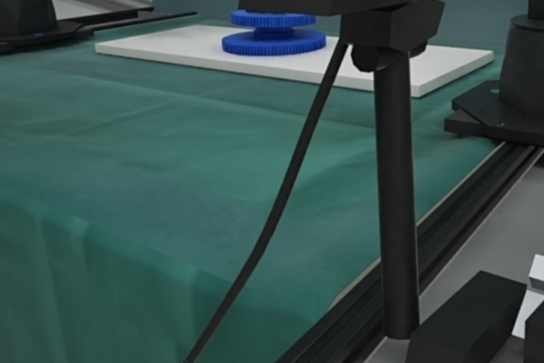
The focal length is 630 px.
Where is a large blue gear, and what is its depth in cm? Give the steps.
Position in the image: (240, 46)
Opposite edges: (221, 44), (326, 40)
Size in pixels = √((326 − 221)² + (44 − 40)²) = 105 px
True size ≈ 14.6 cm
Distance = focal length × true size / size in pixels = 630 × 14.6 / 105 = 87.6 cm
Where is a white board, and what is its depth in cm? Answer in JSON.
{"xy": [193, 46], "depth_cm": 92.5}
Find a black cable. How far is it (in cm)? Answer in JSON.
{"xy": [266, 238], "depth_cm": 28.6}
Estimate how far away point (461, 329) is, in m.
0.262
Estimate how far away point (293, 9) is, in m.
0.203
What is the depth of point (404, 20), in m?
0.248
